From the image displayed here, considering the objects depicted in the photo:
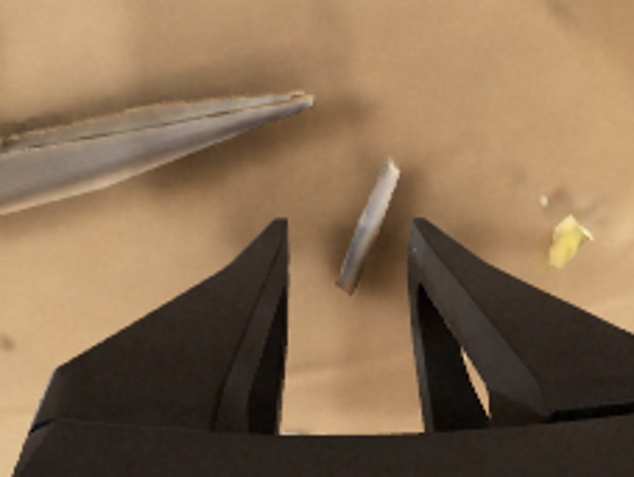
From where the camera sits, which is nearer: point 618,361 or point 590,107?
point 618,361

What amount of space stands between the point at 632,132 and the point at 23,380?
7.03 inches

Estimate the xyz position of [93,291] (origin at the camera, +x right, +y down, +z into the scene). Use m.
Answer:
(-0.056, 0.014, 0.157)

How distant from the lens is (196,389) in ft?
0.20

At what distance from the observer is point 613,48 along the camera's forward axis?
0.379ft

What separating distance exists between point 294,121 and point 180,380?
7.3 centimetres

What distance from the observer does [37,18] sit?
11.1 centimetres

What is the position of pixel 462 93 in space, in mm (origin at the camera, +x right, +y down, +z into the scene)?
(28, -28, 122)

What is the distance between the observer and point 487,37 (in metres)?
0.12

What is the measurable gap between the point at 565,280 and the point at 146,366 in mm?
119

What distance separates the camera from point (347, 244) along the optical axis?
0.15 meters

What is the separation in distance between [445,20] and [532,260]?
0.214 feet

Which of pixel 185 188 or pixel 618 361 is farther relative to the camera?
pixel 185 188

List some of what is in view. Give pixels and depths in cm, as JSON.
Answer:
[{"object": "red handled scissors", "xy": [60, 152], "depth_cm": 12.1}]

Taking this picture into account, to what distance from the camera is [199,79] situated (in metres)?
0.12

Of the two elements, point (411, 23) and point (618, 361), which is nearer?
point (618, 361)

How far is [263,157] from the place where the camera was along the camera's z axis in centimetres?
13.2

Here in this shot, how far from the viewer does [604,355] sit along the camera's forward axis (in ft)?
0.22
